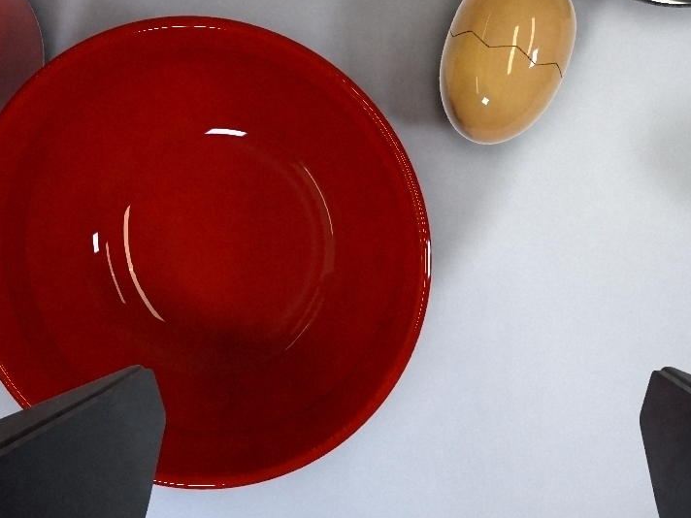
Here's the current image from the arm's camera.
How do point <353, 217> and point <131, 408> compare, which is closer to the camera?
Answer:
Point <131, 408>
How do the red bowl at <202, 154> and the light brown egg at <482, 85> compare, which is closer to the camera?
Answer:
The light brown egg
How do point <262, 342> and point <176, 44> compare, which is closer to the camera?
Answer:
Point <176, 44>
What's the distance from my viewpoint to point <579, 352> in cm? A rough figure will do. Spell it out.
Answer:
Thirty-eight centimetres
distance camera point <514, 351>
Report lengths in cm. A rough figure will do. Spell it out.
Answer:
Thirty-nine centimetres
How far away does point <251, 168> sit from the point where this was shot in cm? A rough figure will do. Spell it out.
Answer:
Thirty-nine centimetres
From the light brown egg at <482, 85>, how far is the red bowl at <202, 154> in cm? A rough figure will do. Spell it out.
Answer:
Twelve centimetres
